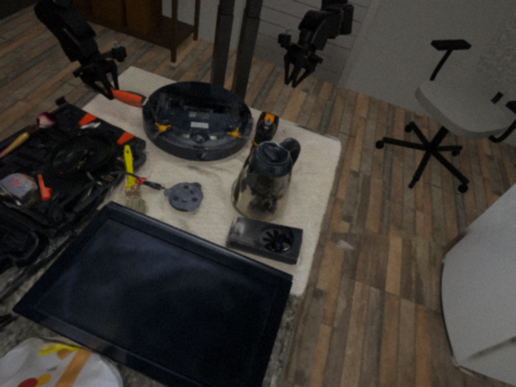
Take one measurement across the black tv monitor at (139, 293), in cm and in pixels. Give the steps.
Physical size ~ 46.6 cm
Edge pixels: (56, 259), (273, 348)
Size in pixels = sqrt((273 - 56)**2 + (348 - 259)**2) = 235 px
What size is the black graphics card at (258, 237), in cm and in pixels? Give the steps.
Physical size ~ 18.0 cm
Edge pixels: (229, 230), (300, 248)
Size in pixels = sqrt((300 - 229)**2 + (248 - 230)**2) = 73 px
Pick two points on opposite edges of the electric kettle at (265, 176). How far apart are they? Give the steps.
Physical size ~ 13.0 cm
Edge pixels: (240, 170), (290, 183)
Size in pixels = sqrt((290 - 240)**2 + (183 - 170)**2) = 52 px
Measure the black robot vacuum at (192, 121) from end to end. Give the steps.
Physical size ~ 33.3 cm
Edge pixels: (142, 121), (252, 121)
Size in pixels = 252 - 142 = 110 px
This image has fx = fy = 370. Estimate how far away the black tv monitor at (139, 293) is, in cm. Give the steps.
Depth = focal length * physical size / size in pixels = 370 * 46.6 / 235 = 73.4 cm
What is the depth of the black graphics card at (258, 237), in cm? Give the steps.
Depth = focal length * physical size / size in pixels = 370 * 18.0 / 73 = 91.2 cm
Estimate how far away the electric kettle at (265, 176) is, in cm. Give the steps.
Depth = focal length * physical size / size in pixels = 370 * 13.0 / 52 = 92.5 cm
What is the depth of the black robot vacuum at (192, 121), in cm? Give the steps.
Depth = focal length * physical size / size in pixels = 370 * 33.3 / 110 = 112.0 cm
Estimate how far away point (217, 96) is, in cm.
119.3
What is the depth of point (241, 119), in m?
1.137
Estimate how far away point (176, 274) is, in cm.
77.4
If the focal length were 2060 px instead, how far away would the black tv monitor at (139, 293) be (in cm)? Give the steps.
Depth = focal length * physical size / size in pixels = 2060 * 46.6 / 235 = 408.5 cm
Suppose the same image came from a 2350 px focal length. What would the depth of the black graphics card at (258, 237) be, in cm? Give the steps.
Depth = focal length * physical size / size in pixels = 2350 * 18.0 / 73 = 579.5 cm
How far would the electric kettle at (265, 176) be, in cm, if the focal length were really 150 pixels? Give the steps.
Depth = focal length * physical size / size in pixels = 150 * 13.0 / 52 = 37.5 cm
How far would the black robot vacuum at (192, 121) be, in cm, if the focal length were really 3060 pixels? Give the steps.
Depth = focal length * physical size / size in pixels = 3060 * 33.3 / 110 = 926.3 cm
